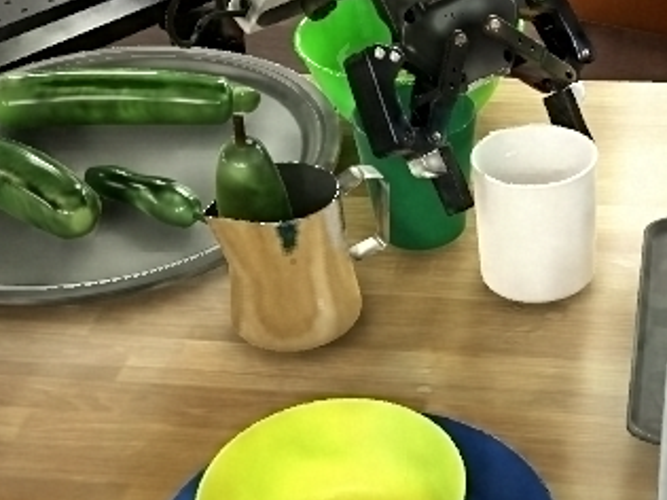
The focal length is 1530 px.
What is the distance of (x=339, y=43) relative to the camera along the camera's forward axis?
3.608 ft

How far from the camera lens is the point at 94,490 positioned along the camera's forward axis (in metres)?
0.785

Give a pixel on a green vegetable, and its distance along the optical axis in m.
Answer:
(242, 176), 0.807 m

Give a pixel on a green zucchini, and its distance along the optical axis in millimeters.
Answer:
(32, 183), 971 millimeters

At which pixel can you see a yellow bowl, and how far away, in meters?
(339, 471), 0.733 meters

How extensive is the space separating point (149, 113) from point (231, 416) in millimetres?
330

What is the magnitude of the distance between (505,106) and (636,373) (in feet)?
1.145

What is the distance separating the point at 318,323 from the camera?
0.853 meters

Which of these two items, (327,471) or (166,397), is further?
(166,397)

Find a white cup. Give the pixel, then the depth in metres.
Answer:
(545, 251), 0.852 metres

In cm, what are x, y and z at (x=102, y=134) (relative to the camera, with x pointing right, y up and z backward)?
(-16.4, 8.3, -110.3)

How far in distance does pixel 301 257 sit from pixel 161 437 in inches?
4.72

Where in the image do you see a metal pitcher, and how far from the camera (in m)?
[286,293], 0.841 m

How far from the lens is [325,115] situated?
1.074 meters

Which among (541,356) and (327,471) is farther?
(541,356)

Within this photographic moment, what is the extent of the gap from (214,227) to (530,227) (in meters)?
0.173

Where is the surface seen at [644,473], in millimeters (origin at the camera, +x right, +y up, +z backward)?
(154, -111, -750)

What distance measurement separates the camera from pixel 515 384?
32.26 inches

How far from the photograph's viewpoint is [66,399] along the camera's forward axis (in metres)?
0.851

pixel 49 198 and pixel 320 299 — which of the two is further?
pixel 49 198

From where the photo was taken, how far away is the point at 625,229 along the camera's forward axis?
36.79 inches

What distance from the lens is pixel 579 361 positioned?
830 millimetres
